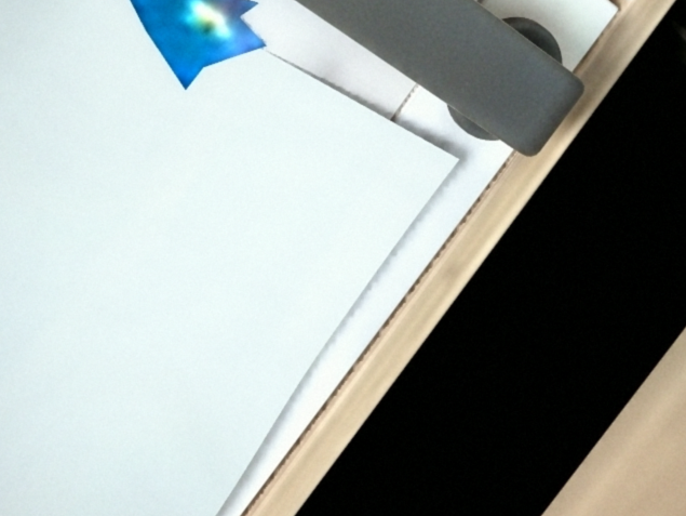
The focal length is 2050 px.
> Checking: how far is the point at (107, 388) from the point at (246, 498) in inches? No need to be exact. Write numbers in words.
Two inches
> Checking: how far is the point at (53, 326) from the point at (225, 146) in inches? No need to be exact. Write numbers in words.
Two inches
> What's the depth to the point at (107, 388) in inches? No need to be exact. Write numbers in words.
Seventeen inches
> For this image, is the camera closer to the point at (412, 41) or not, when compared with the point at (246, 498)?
Yep
